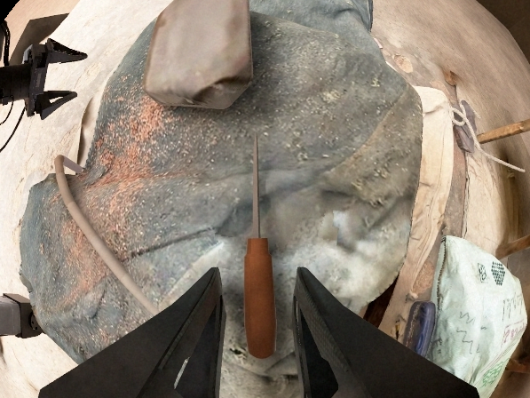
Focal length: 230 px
Input: Estimate the distance between the fingertips and the long thin brown cylinder @ (83, 225). In metres, please. Leave out the unit.
Output: 0.106
Input: How should the jaws travel relative to themselves to get to the grey-brown block? In metres, please. Leave out the unit. Positive means right and down and forward.
Output: (-0.023, -0.089, 0.046)
Input: How far should I advance the hand so its fingertips are level with pixel (121, 84)? In metres, please. Leave out the unit.
Output: 0.073
Input: Please state the horizontal and vertical adjustment that aligns the gripper's axis with pixel (417, 127). In metres, please. Leave out the unit. Positive means right and down.
Output: (0.101, -0.061)
Input: remaining TCP advance to pixel (35, 201)? In metres, please. Leave out the unit.
Output: 0.038
Input: Is pixel (35, 201) left or right of the robot hand?
Output: left
Input: Alignment to pixel (121, 84), two components please: lateral and vertical. In metres, please. Leave out the unit. Positive means right and down.
Output: (-0.089, -0.092)
Input: Am I supposed to move up or down in my camera frame to point at pixel (35, 201)?
Output: up
